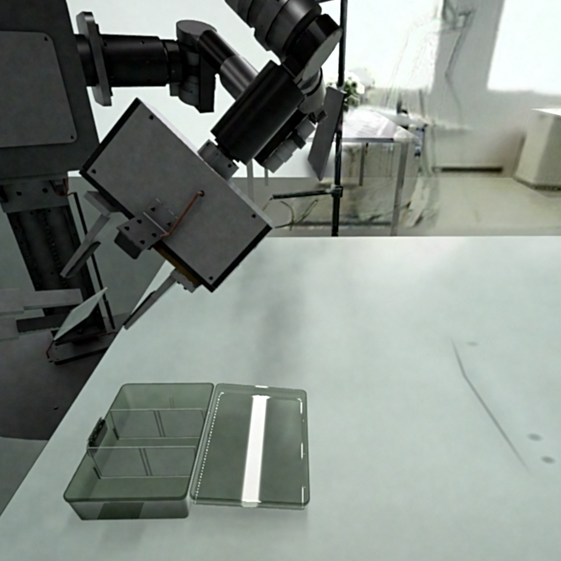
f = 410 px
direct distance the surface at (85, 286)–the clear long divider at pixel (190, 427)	890 mm
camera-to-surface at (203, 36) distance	845 mm
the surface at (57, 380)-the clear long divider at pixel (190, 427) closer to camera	The clear long divider at pixel (190, 427)
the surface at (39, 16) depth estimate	737 mm
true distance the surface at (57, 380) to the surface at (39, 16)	855 mm
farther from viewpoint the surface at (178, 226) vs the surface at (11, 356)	The surface at (11, 356)
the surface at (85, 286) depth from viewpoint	1234 mm
